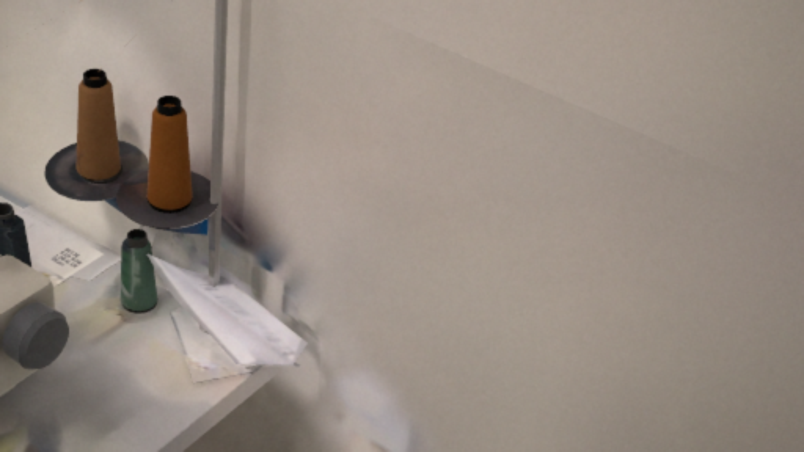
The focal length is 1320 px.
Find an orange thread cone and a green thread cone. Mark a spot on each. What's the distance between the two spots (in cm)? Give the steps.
Orange thread cone: pixel (176, 157), depth ≈ 161.6 cm
Green thread cone: pixel (145, 287), depth ≈ 180.4 cm
Difference in the image plane ≈ 18.4 cm
Depth difference = 180.4 - 161.6 = 18.8 cm
Distance = √(difference in the image plane² + depth difference²) = √(18.4² + 18.8²) = 26.3 cm
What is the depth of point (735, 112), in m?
1.239
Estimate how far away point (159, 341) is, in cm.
178.7
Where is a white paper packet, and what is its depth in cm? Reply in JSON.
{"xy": [206, 358], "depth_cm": 176.6}
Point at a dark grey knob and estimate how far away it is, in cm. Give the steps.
Pixel: (29, 339)
Edge pixels: (17, 364), (53, 309)
Span in the image = √((53 - 17)² + (364 - 309)²) = 66 px
True span ≈ 7.3 cm
Depth = focal length × true span / span in the image = 1320 × 7.3 / 66 = 146.0 cm
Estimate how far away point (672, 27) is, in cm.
123.7
